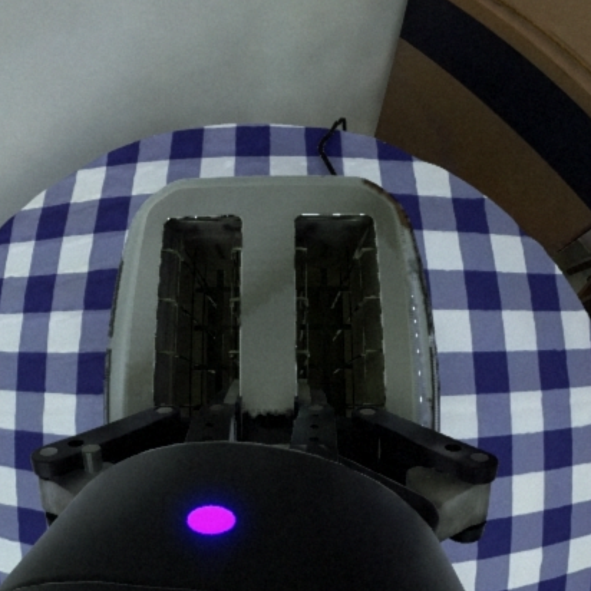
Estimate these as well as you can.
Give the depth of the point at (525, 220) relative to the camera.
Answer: Around 81.5 centimeters.
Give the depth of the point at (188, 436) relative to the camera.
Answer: Around 10.7 centimeters.
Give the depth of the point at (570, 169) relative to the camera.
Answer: Around 62.7 centimeters.
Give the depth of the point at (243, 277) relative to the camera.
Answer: Around 17.2 centimeters.
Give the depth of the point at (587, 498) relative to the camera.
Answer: Around 34.7 centimeters.
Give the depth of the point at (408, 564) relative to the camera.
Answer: Around 3.7 centimeters.
